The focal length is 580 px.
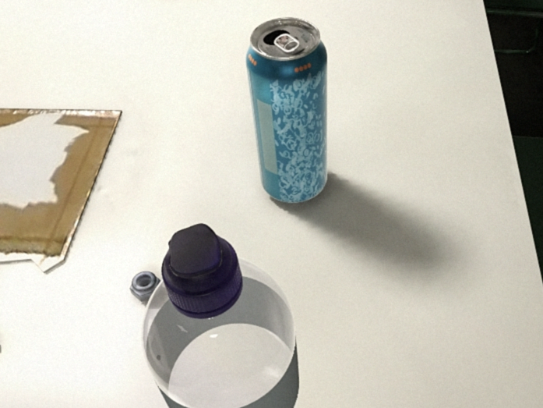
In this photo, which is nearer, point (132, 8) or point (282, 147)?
point (282, 147)

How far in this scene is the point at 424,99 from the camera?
64.3cm

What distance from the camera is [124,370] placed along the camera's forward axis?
0.460 metres

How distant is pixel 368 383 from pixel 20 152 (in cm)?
43.5

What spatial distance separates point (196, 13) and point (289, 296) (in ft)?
1.509

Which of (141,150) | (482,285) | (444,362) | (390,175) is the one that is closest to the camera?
(444,362)

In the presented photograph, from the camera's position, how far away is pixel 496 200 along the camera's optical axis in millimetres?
544

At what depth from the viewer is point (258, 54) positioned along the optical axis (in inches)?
17.37

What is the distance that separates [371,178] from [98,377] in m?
0.306

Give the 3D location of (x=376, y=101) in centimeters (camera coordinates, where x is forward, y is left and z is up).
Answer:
(64.7, -11.7, 11.4)

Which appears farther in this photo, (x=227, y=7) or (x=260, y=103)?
(x=227, y=7)

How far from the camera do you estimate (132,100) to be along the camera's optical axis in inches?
26.71

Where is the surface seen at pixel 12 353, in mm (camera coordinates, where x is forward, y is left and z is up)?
(478, 211, -121)

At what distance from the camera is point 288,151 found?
19.62 inches

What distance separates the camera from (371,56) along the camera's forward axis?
70.0 cm

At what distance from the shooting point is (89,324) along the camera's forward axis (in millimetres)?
490

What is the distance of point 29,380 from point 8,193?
21.1cm

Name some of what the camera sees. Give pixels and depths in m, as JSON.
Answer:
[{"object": "blue drink can", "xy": [298, 51], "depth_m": 0.444}, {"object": "plastic water bottle", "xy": [193, 339], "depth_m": 0.241}]
